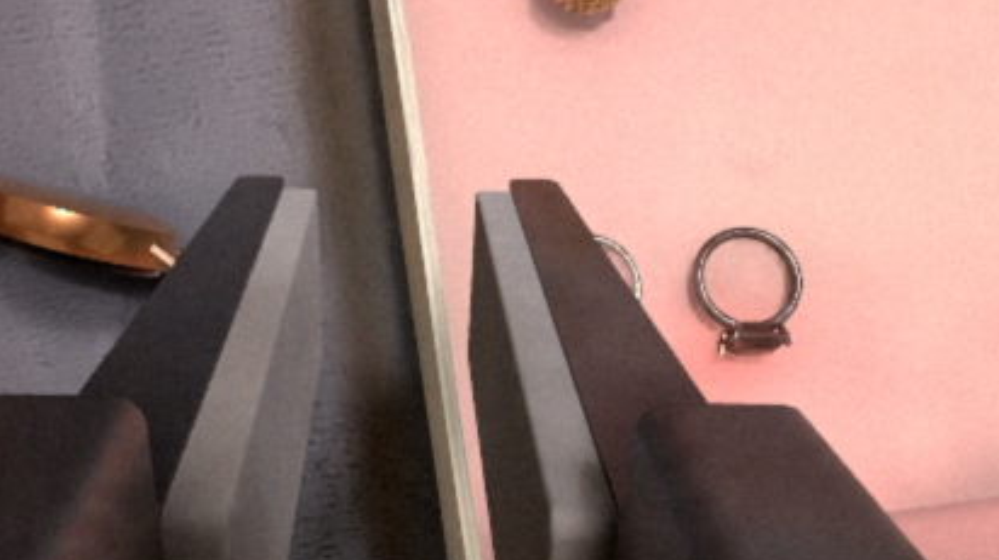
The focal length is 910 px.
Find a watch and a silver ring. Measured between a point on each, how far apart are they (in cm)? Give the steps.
Watch: pixel (141, 233), depth ≈ 15.2 cm
Silver ring: pixel (743, 345), depth ≈ 16.1 cm
Difference across the image ≈ 10.5 cm
Depth difference = 16.1 − 15.2 = 0.9 cm
Distance = √(difference across the image² + depth difference²) = √(10.5² + 0.9²) = 10.5 cm
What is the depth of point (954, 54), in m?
0.17
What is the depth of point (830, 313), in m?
0.17
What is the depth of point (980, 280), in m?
0.17
